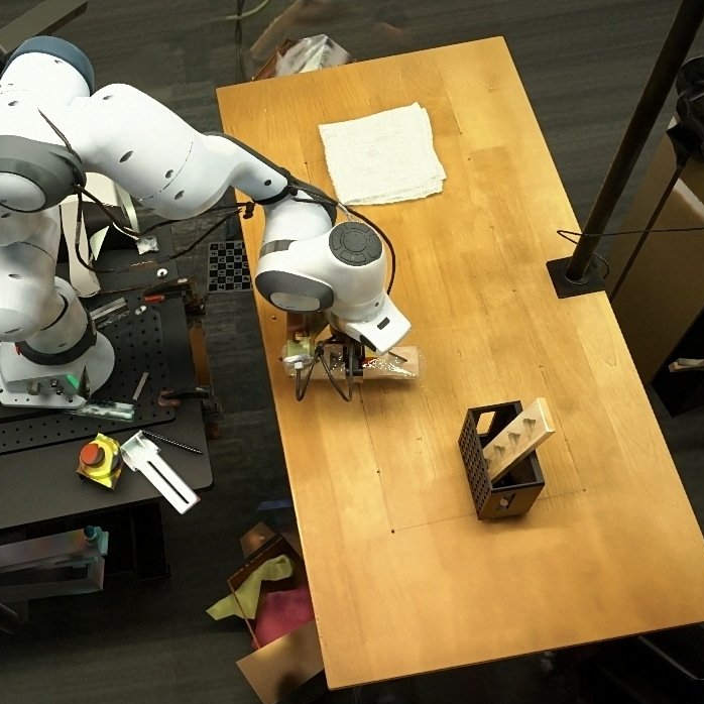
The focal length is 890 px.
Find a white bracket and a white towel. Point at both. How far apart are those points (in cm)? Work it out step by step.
White bracket: at (137, 452), depth ≈ 158.6 cm
White towel: at (358, 156), depth ≈ 170.5 cm
Gap in the image plane ≈ 69.2 cm
Depth gap = 170.5 - 158.6 = 11.9 cm
Total distance = √(gap in the image plane² + depth gap²) = √(69.2² + 11.9²) = 70.2 cm
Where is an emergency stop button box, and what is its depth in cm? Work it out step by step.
Position in the image: (101, 465)
Edges: (95, 480), (108, 437)
Span in the image = √((108 - 95)² + (480 - 437)²) = 45 px
Physical span ≈ 8.1 cm
Depth = focal length × physical span / span in the image = 890 × 8.1 / 45 = 160.2 cm
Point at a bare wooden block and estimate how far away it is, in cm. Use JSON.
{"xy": [518, 434], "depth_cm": 130.3}
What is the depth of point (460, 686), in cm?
209.8
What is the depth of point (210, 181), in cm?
106.3
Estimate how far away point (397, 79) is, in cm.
179.2
